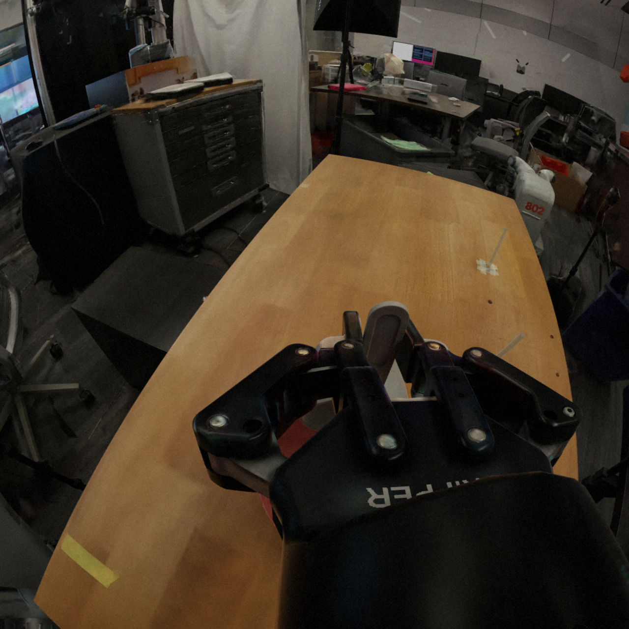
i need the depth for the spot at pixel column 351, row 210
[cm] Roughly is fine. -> Maybe 66 cm.
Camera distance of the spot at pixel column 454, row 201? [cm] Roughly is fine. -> Close to 72 cm.
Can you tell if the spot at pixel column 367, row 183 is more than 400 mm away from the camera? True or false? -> true
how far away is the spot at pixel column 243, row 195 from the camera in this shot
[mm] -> Around 1789 mm.
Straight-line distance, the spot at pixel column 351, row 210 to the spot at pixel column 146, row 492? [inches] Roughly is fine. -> roughly 25 in
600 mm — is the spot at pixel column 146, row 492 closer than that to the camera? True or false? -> true
